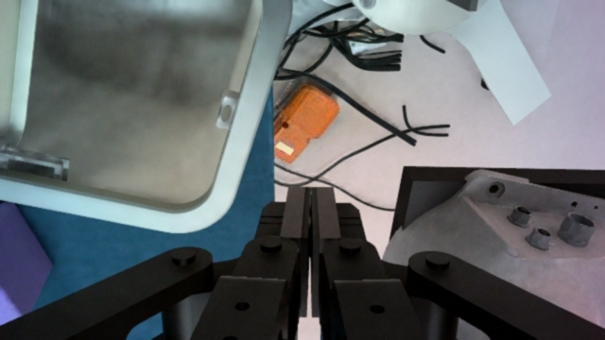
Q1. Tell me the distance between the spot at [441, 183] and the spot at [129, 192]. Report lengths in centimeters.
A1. Approximately 25.7 centimeters.

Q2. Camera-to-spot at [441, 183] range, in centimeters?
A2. Approximately 42.4 centimeters.

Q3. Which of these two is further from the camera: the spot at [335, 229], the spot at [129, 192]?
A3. The spot at [129, 192].

